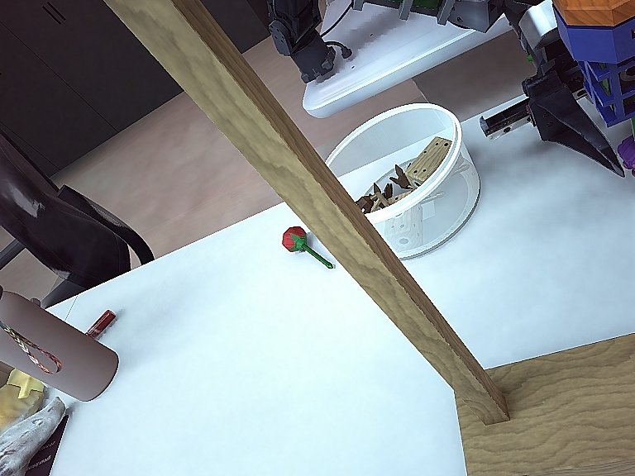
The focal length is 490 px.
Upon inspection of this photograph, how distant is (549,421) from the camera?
292 millimetres

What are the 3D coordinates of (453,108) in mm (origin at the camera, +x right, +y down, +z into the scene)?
(265, -252, 958)

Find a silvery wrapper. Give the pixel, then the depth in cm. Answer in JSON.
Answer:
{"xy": [15, 440], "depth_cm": 60.1}

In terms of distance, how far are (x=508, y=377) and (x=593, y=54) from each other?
0.20m

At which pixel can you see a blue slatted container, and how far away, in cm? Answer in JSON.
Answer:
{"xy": [590, 49], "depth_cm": 24.9}

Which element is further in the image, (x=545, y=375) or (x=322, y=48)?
(x=322, y=48)

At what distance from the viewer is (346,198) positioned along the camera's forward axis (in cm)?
19.6

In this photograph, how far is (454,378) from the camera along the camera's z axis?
271 millimetres

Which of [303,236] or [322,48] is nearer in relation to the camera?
[303,236]

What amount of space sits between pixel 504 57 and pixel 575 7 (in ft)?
2.30

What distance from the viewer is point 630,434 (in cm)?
26.6

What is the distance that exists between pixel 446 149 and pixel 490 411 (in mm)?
277

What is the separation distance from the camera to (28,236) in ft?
3.78

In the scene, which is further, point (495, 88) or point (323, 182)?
point (495, 88)

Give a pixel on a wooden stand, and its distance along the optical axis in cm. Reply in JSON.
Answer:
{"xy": [551, 421], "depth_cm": 29.1}

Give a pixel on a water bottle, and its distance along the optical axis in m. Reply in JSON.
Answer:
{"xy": [80, 359], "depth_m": 0.608}

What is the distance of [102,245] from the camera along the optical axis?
142.7 cm

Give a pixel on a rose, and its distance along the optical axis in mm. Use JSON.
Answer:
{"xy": [293, 237], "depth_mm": 568}

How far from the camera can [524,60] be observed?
2.846 ft

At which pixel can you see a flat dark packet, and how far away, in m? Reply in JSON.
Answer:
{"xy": [40, 463], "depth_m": 0.610}

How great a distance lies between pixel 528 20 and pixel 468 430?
0.898ft

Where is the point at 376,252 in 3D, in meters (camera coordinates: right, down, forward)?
(0.024, 0.006, 0.203)

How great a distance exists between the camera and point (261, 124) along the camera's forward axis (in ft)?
0.53
